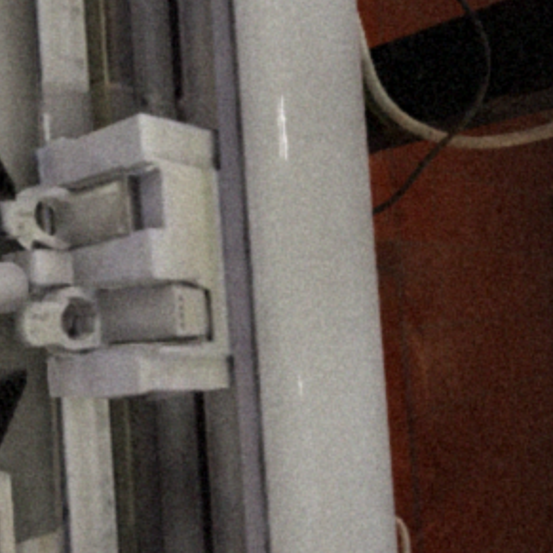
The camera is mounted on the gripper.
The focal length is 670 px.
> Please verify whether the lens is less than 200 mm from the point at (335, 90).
No
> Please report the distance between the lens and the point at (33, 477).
Looking through the camera, the point at (33, 477) is about 264 mm away.
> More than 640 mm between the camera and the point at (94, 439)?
No
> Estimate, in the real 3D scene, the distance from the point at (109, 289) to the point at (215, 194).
A straight line from the point at (109, 289) to the point at (215, 194) would be 54 mm long.
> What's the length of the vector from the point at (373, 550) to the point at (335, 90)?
Measured in 3D, the distance from the point at (373, 550) to the point at (335, 90) is 179 mm.
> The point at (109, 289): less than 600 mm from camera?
Yes
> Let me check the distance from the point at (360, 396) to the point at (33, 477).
Taking depth into account, the point at (360, 396) and the point at (33, 477) are 134 mm apart.
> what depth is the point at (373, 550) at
The point at (373, 550) sits 257 mm from the camera.
